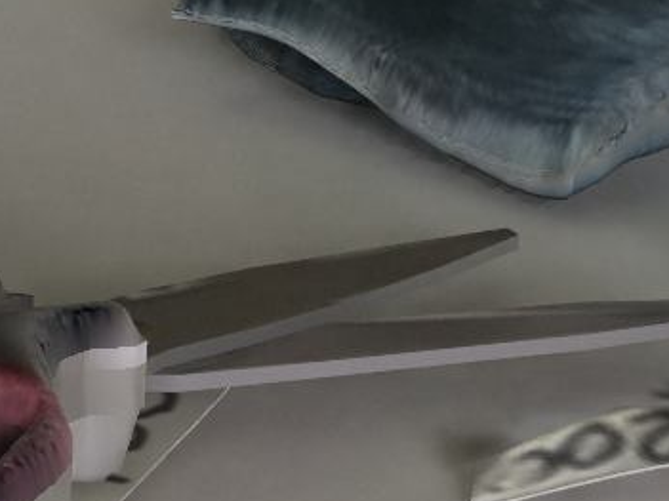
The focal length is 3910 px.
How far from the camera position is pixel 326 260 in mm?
430

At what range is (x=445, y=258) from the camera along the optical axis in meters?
0.44

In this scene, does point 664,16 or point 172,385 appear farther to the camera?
point 664,16

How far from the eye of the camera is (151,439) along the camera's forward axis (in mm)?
393

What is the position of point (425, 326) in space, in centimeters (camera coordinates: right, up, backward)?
(1.0, -0.8, -41.5)

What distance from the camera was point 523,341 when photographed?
414 mm

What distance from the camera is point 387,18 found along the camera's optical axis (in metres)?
0.51

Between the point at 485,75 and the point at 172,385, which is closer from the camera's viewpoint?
the point at 172,385

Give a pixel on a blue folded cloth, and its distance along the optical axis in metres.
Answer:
(589,61), 0.496 metres

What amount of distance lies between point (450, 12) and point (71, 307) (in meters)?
0.14

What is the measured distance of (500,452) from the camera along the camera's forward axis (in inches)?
15.67

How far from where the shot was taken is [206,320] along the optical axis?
1.309 ft

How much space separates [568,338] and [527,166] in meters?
0.07

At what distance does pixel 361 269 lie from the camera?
428mm

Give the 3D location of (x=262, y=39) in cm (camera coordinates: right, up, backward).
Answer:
(-1.0, 2.9, -54.4)

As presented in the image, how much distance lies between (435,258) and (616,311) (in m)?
0.02
